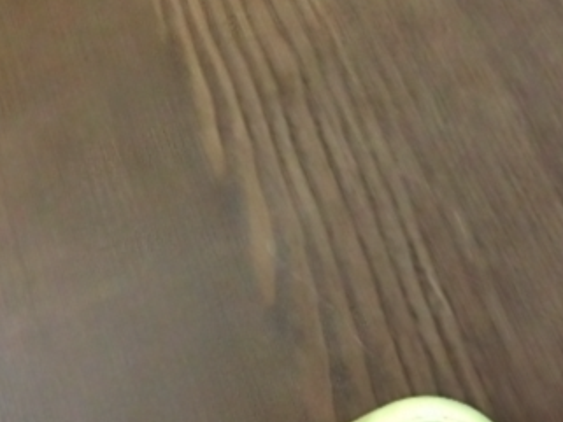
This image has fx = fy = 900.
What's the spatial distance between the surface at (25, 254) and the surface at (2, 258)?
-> 0.9cm.
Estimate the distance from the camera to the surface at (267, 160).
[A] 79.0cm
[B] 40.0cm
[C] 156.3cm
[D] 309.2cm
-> B
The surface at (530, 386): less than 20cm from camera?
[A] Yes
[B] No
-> B
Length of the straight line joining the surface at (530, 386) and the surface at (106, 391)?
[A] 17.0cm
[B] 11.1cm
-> A
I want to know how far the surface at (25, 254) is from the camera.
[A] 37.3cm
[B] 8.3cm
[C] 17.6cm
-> A
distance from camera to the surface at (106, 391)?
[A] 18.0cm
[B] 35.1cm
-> B
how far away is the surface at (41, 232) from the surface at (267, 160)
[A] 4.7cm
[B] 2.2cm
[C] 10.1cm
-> C
